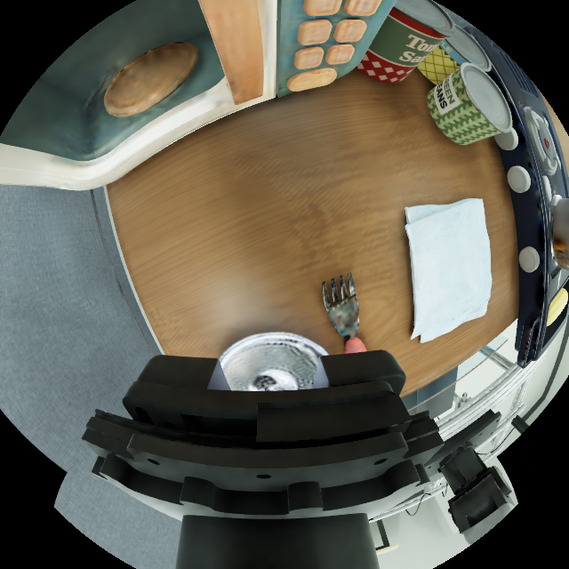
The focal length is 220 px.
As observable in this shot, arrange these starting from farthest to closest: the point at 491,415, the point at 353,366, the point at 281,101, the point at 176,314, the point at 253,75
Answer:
the point at 491,415
the point at 176,314
the point at 281,101
the point at 253,75
the point at 353,366

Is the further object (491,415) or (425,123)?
(491,415)

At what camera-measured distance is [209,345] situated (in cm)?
16.5

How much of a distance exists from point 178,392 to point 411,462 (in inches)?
1.93

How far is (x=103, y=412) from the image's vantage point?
3.4 centimetres

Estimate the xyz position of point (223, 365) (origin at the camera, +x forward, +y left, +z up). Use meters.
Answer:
(0.148, 0.044, -0.059)

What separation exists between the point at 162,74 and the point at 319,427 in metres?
0.200

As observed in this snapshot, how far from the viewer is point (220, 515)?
27 mm

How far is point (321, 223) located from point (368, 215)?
1.40 inches

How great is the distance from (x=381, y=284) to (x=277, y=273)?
0.079m

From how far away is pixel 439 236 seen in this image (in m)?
0.134

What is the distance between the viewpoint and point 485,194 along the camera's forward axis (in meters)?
0.139

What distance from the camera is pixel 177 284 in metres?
0.152

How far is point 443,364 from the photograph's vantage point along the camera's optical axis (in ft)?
0.592

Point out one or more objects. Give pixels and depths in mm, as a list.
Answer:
- brown plate [138,86]: 86 mm
- red handled fork [345,324]: 158 mm
- light blue cloth [442,272]: 144 mm

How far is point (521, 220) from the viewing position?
134 millimetres

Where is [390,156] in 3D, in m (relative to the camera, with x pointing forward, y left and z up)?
(0.133, -0.080, 0.097)

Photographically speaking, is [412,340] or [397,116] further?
[412,340]
